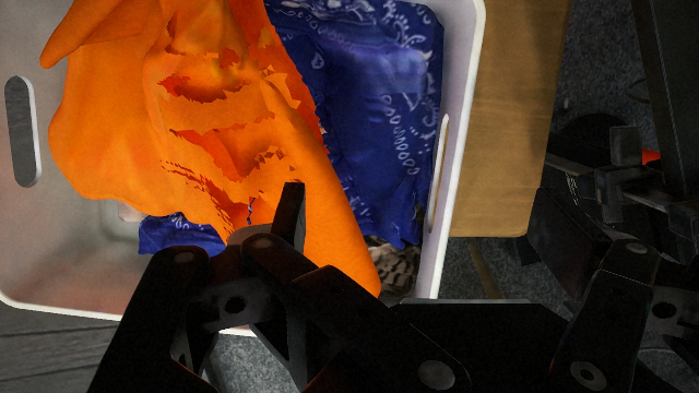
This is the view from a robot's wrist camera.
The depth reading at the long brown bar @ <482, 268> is 110.2 centimetres.
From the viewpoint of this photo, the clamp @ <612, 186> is 38.1 centimetres away.
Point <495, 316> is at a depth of 9.7 centimetres.
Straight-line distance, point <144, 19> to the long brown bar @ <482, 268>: 98.8 centimetres.
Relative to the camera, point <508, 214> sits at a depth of 51.6 centimetres.
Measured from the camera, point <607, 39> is 109.8 centimetres away.
